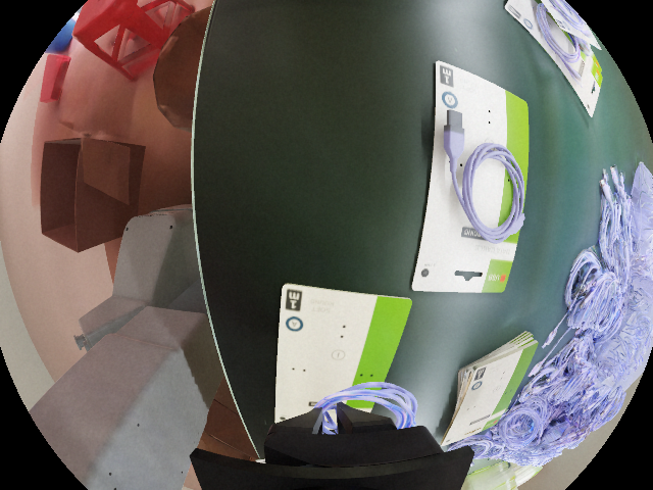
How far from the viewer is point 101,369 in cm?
17.9

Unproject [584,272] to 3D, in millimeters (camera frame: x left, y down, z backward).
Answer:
(-330, 35, -169)

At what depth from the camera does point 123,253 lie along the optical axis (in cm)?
49.6

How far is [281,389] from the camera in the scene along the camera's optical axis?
19.3cm

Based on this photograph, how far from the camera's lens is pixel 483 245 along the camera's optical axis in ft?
0.535

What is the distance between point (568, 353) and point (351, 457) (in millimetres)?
431

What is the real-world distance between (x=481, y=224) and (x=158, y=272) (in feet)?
2.109

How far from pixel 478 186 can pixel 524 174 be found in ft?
0.199

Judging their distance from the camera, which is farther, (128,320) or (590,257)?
(128,320)

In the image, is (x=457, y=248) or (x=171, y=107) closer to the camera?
(x=457, y=248)

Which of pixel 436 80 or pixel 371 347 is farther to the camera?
pixel 371 347

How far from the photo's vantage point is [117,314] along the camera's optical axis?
1.241 feet

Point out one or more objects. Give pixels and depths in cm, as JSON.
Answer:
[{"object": "card pack", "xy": [486, 384], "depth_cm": 19.0}, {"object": "purple coiled cable", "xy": [509, 226], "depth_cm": 15.3}]

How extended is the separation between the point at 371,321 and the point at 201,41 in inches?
33.86

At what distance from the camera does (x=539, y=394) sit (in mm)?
226

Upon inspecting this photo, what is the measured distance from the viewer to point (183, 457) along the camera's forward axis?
0.198 metres

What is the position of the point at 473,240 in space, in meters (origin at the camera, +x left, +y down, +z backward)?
(-0.117, -0.004, -0.162)

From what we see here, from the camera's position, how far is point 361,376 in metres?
0.190
